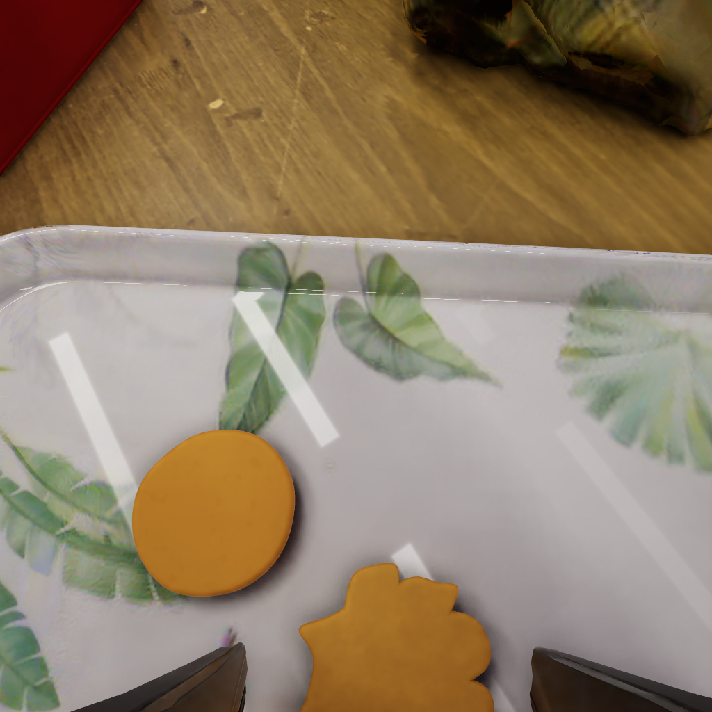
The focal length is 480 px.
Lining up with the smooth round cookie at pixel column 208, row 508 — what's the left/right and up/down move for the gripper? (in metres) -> Left by 0.046 m, up by 0.003 m
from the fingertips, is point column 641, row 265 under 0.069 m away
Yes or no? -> No
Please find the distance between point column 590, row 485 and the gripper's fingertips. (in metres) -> 0.076 m
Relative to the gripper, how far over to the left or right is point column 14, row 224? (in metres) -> Left by 0.136 m
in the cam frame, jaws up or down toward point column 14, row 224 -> Up
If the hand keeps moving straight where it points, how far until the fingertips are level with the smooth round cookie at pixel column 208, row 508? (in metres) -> 0.035 m
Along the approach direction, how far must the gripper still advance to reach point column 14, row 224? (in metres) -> 0.115 m
